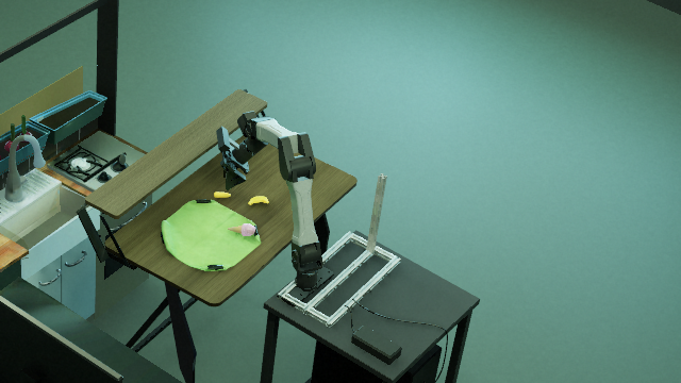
Operator: Work out how far the light green cloth at (214,251) is from the camera's viewpoint. Answer in a sentence.
Robot: It's 4.42 m away.
Operator: Let me know the depth of the spot at (209,295). Answer in a sentence.
Robot: That's 4.27 m.
Operator: the depth at the spot at (437,292)? Tell me briefly.
Robot: Around 4.45 m.
Operator: What is the distance between the camera and the spot at (125,234)? Answer in a sentence.
Robot: I'd say 4.44 m.
Operator: In this image, is the spot at (266,359) over 2.7 m away from the camera? (yes/no)
Robot: yes
Operator: how far away is the spot at (252,197) from the camera in this shot
Answer in a sentence.
Robot: That's 4.65 m.
Operator: What distance is the spot at (209,238) from the camera at? Answer in a sentence.
Robot: Its depth is about 4.46 m.
